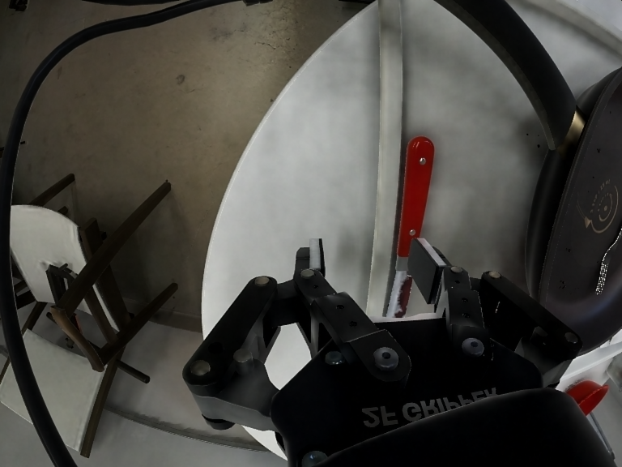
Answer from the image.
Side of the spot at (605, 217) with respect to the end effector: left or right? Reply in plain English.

The side of the gripper that the spot at (605, 217) is on is the right.

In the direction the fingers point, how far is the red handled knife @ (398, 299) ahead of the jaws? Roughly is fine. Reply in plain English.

The axial distance from the jaws to the red handled knife @ (398, 299) is 4 cm.

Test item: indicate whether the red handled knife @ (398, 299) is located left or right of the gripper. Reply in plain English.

Compared with the jaws, the red handled knife @ (398, 299) is off to the right.

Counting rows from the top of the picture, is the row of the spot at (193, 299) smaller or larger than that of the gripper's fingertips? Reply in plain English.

The row number is larger for the spot at (193, 299).

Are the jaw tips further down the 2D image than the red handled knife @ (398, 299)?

No.

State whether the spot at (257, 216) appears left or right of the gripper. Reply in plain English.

The lateral correction needed for the spot at (257, 216) is to the left.

